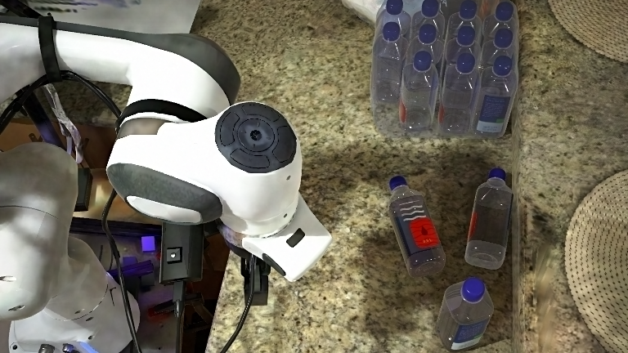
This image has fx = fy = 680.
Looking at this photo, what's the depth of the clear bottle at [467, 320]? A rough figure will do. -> The distance between the lens and the clear bottle at [467, 320] is 95 centimeters.
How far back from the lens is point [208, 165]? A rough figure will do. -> Point [208, 165] sits 58 centimeters from the camera.
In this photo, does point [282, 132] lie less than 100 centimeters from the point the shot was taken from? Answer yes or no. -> Yes.
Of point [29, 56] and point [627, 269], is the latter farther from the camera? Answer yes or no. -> Yes.
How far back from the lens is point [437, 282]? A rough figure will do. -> The distance from the camera to point [437, 282] is 113 centimeters.
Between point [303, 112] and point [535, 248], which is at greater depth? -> Given point [303, 112] and point [535, 248], the farther one from the lens is point [303, 112].
